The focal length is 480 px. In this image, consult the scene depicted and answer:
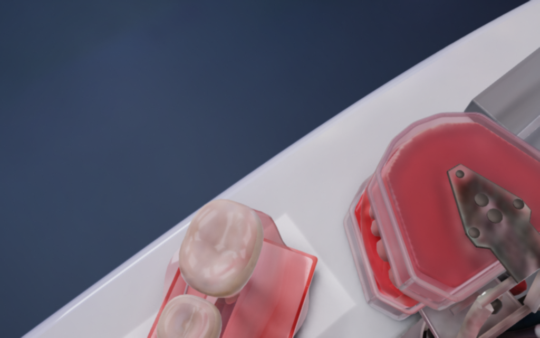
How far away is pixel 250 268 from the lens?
0.147m

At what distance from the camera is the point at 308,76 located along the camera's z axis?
4.769ft

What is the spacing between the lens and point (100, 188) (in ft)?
4.214

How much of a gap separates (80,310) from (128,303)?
0.071 feet

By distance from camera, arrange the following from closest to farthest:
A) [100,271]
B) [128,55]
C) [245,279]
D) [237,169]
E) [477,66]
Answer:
[245,279] < [477,66] < [100,271] < [237,169] < [128,55]

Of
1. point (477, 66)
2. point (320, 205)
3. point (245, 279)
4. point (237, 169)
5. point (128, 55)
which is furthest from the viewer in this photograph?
point (128, 55)

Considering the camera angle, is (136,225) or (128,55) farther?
(128,55)

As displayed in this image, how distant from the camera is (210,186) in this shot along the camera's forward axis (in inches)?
50.82

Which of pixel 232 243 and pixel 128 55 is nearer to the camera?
pixel 232 243

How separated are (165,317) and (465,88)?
0.715 feet

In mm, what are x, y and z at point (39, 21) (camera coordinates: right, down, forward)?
(-729, -464, 1531)

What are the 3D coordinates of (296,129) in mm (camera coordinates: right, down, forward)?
(75, -113, 1373)

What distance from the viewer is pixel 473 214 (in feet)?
0.566

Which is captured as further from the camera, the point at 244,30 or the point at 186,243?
the point at 244,30

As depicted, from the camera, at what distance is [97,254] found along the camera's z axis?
1206mm

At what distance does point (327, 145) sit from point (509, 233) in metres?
0.111

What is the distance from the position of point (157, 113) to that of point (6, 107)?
433mm

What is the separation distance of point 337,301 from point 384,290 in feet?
0.089

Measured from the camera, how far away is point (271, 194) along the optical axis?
0.248m

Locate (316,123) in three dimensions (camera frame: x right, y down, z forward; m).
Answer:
(0.132, -0.129, 1.381)

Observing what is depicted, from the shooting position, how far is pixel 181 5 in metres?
1.570

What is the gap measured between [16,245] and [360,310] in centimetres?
120.5

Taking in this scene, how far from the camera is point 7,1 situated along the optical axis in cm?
156.6
